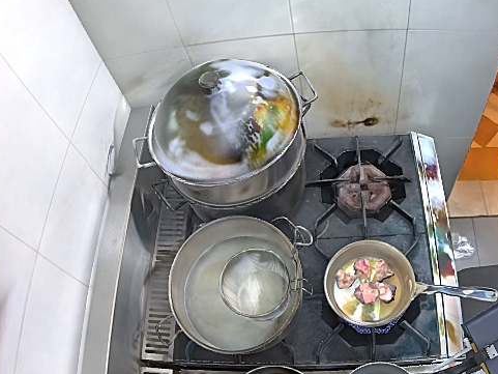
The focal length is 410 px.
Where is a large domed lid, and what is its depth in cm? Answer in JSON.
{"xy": [196, 127], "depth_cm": 73.7}
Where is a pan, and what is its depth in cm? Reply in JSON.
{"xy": [361, 314], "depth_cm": 88.2}
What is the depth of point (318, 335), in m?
0.902
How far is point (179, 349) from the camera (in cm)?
91.8
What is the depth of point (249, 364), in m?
0.887
